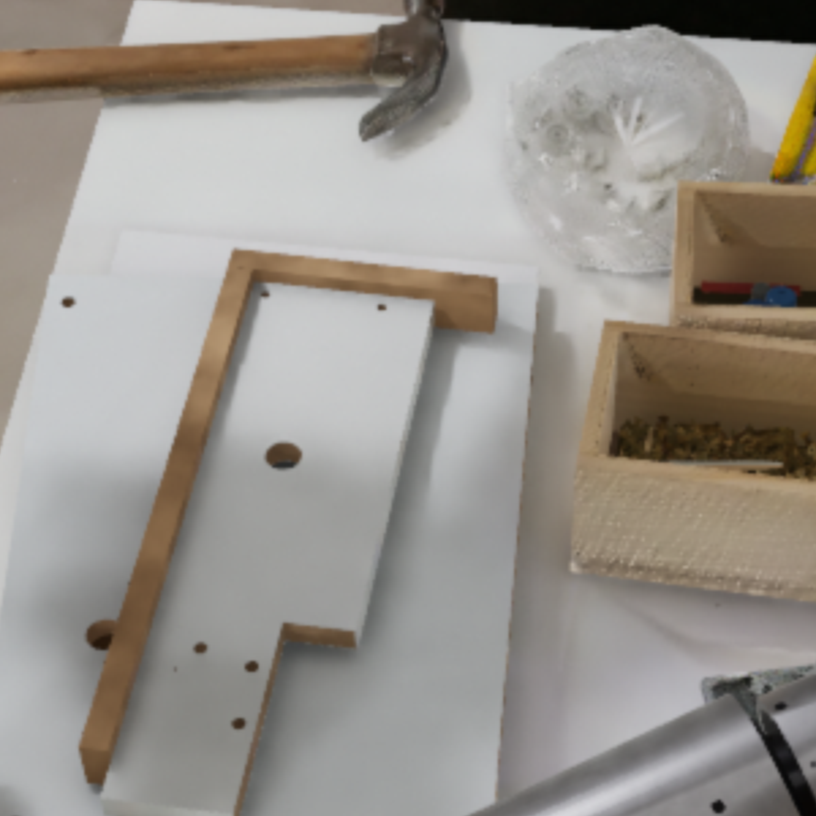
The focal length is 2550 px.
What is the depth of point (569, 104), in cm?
147.9
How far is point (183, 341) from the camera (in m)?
1.35
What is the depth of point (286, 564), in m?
1.23
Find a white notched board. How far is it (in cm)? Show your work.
Location: (270, 537)
Opposite edges: (155, 501), (374, 569)
Span in pixels = √((374 - 155)² + (569 - 501)²) = 229 px
Physical span ≈ 11.3 cm
Distance from the camera = focal length · physical span / span in pixels = 2550 · 11.3 / 229 = 125.8 cm
